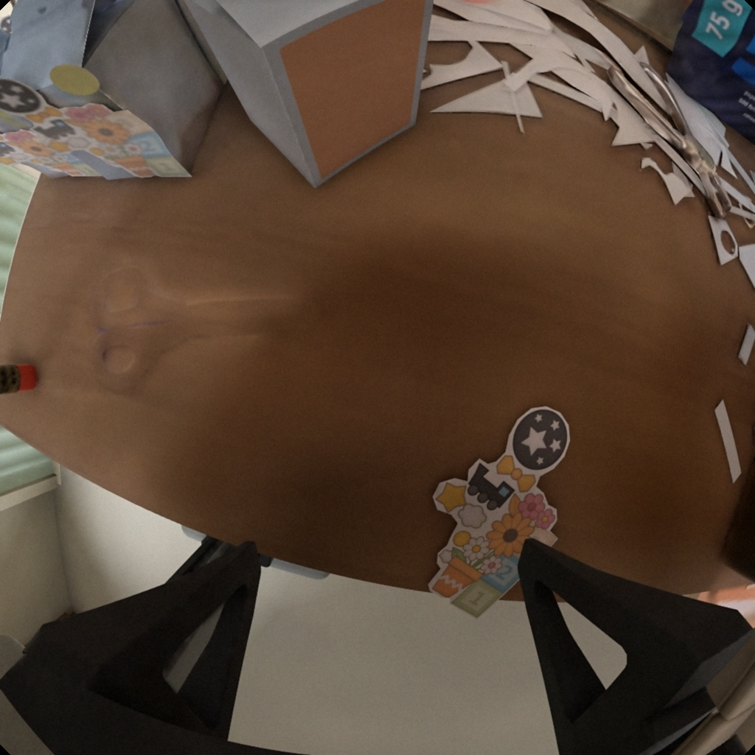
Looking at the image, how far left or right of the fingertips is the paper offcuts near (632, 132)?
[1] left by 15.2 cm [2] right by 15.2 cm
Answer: 2
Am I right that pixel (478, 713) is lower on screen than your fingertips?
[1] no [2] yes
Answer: 2
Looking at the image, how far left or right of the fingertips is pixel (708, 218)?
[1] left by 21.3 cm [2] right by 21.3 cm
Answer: 2
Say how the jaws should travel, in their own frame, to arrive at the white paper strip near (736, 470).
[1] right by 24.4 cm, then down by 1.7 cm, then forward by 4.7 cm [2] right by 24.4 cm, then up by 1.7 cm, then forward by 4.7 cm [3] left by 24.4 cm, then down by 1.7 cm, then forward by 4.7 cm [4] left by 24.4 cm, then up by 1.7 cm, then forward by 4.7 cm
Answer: 1
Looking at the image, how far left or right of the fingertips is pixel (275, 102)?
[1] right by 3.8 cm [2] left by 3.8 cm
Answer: 2
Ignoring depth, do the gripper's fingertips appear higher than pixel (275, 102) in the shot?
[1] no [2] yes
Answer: 1
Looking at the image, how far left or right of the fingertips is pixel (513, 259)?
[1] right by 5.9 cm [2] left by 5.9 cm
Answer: 1
